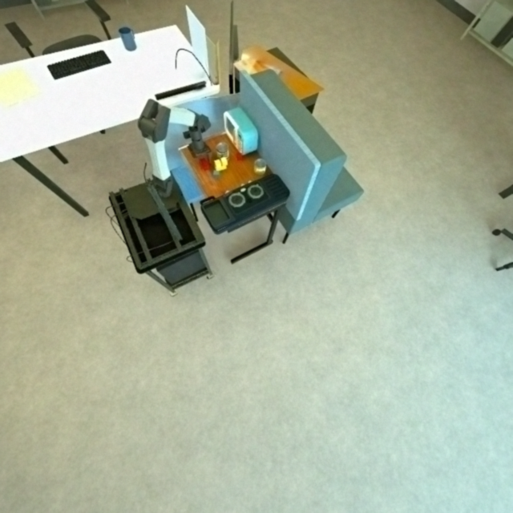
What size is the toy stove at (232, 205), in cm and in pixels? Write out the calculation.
Physical span ≈ 46.8 cm
Opposite edges: (206, 219), (282, 181)
Span in the image = sqrt((282 - 206)^2 + (219 - 181)^2) = 85 px
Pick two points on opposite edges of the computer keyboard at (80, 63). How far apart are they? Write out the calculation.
Physical span ≈ 35.7 cm
Opposite edges: (50, 72), (107, 55)
Span in the image = sqrt((107 - 50)^2 + (72 - 55)^2) = 59 px
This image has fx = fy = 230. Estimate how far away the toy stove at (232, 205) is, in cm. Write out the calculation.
Distance = focal length * physical span / span in the image = 230 * 46.8 / 85 = 126.6 cm
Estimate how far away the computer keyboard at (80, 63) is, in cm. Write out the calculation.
Distance = focal length * physical span / span in the image = 230 * 35.7 / 59 = 139.2 cm
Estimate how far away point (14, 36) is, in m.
1.57
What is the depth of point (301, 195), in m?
1.18
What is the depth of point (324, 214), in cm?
163.1
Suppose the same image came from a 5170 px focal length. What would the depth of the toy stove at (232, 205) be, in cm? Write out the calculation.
Distance = focal length * physical span / span in the image = 5170 * 46.8 / 85 = 2846.5 cm
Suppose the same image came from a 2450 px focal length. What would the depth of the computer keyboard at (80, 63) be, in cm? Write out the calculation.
Distance = focal length * physical span / span in the image = 2450 * 35.7 / 59 = 1482.5 cm
